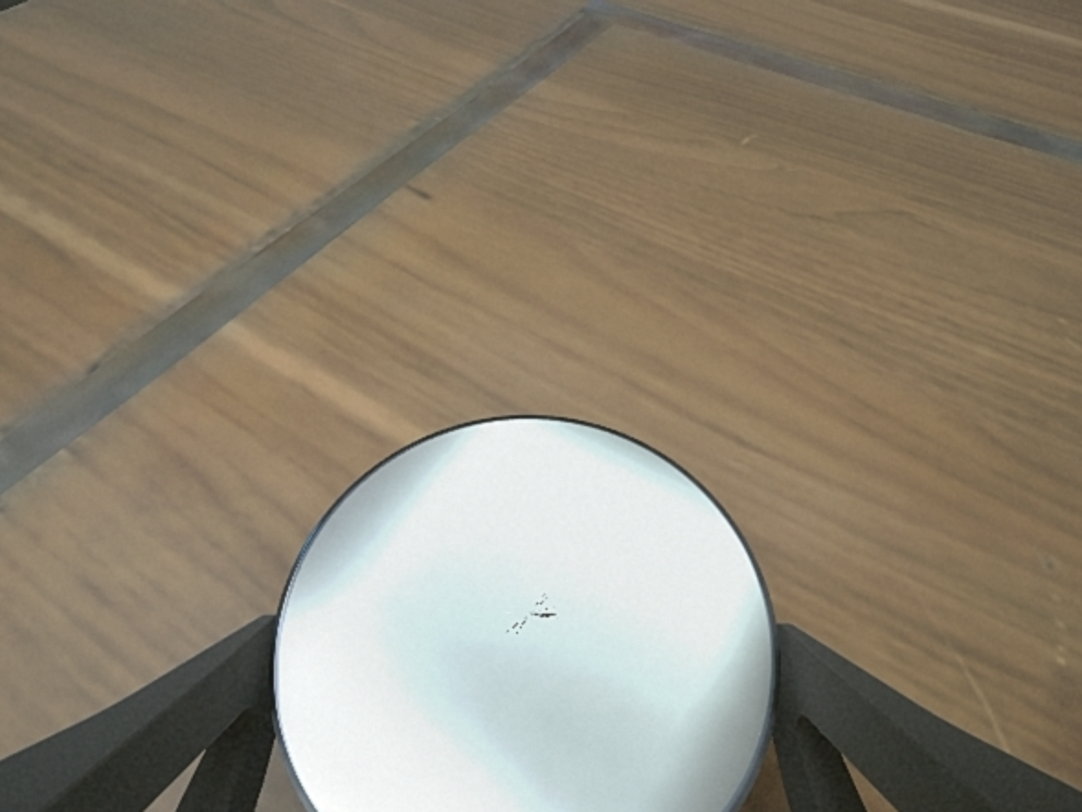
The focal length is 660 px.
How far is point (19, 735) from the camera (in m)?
0.130
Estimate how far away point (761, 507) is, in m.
0.163
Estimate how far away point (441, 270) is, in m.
0.208
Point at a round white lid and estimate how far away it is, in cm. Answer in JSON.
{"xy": [618, 687], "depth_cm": 10.2}
